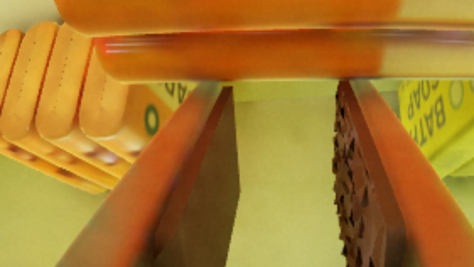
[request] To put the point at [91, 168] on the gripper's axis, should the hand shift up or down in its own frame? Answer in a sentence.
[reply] Move down.
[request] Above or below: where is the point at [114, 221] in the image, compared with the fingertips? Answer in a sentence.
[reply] In the image, the point at [114, 221] is below the fingertips.
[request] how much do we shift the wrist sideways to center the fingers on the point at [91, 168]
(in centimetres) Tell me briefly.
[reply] Maybe 6.6 centimeters left.
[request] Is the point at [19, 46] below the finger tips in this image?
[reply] No.
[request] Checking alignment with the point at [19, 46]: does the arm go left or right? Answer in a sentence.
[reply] I'd say left.
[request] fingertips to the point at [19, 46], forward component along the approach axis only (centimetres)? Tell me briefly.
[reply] 3.5 centimeters or so.
